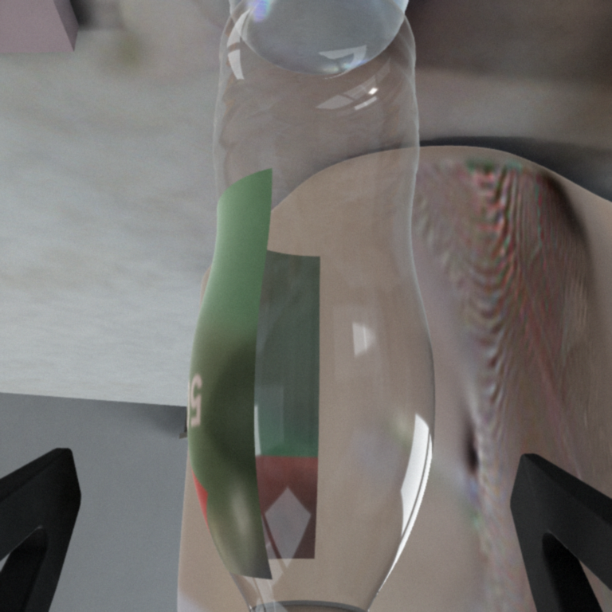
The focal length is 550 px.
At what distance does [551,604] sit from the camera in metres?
0.097

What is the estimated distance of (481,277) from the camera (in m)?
0.235

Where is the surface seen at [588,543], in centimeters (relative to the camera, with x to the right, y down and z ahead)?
(4.3, 3.6, 8.5)

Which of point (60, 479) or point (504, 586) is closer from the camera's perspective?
point (60, 479)

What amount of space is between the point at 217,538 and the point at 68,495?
33mm

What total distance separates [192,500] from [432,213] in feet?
0.744

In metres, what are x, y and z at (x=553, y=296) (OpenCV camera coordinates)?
(0.109, -0.004, 0.244)

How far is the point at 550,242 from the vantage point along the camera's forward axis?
252 millimetres

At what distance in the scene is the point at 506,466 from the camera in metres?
0.207

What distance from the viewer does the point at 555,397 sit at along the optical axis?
23.0 cm

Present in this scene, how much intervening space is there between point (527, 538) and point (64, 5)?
20.9 centimetres

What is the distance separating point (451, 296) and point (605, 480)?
0.101 meters

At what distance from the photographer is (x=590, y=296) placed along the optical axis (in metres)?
0.255

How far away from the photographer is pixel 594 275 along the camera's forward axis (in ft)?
0.854

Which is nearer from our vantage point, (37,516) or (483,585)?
(37,516)

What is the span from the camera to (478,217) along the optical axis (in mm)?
245

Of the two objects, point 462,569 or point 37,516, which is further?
point 462,569
